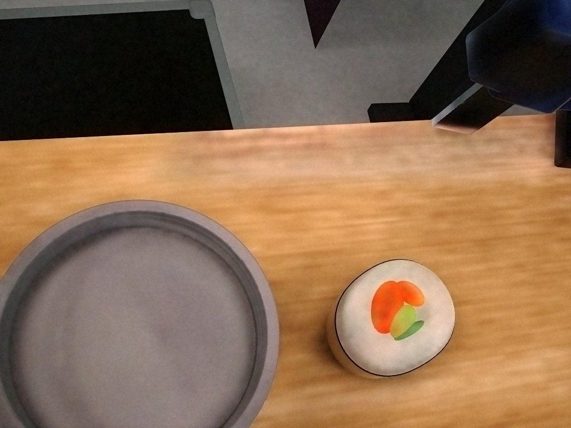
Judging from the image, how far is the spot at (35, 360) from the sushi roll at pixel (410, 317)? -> Looks like 10.3 cm.
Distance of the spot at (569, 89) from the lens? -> 20.6 cm.
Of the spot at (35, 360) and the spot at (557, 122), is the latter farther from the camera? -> Yes
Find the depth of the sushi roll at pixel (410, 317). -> I'd say 17.6 cm.
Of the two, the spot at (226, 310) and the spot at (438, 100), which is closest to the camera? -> The spot at (226, 310) sits closer.
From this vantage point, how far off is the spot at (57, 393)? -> 13.6 cm from the camera.
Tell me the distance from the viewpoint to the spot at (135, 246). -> Around 15.3 cm.
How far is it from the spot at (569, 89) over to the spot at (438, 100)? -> I get 84.8 cm.
